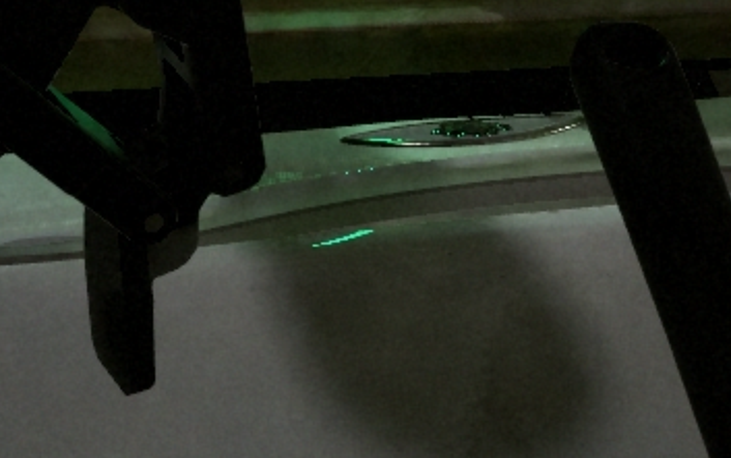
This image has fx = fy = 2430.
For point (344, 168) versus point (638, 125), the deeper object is point (344, 168).
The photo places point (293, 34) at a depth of 1055 millimetres.
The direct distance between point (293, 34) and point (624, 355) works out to 346 millimetres.
